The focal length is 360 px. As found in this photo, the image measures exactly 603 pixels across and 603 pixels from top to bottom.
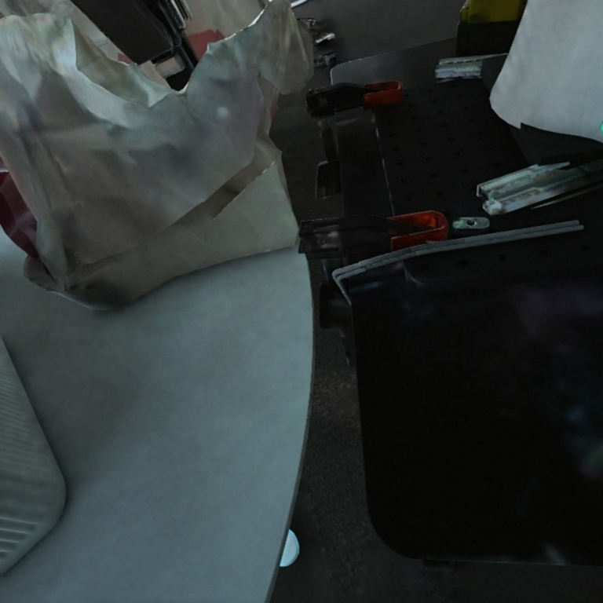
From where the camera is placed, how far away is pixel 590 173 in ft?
0.806

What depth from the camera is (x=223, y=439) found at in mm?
233

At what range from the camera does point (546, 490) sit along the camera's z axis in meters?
0.176

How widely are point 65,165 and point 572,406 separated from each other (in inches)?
13.12

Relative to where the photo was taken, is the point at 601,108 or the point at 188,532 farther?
the point at 601,108

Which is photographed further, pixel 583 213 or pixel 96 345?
pixel 96 345

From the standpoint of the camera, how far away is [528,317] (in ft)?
0.758

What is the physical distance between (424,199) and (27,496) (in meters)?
0.335

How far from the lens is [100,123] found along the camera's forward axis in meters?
0.204

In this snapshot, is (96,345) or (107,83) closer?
(107,83)

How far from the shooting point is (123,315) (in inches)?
12.56

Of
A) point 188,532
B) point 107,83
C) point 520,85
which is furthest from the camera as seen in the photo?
point 520,85

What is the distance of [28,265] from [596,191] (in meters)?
0.430

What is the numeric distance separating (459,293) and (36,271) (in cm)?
32.3

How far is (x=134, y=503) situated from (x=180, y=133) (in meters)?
0.224

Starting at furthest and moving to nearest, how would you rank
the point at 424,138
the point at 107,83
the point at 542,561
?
the point at 424,138
the point at 107,83
the point at 542,561

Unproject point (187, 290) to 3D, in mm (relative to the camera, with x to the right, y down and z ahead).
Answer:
(-103, -10, 320)

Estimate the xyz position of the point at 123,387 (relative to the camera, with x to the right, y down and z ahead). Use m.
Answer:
(-0.137, 0.066, 0.273)

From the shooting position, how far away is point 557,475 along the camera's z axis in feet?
0.585

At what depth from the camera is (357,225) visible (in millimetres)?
249

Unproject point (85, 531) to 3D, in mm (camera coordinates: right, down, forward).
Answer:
(-132, 140, 217)

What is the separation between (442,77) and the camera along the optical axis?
1.267 feet

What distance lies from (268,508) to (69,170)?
0.242 metres
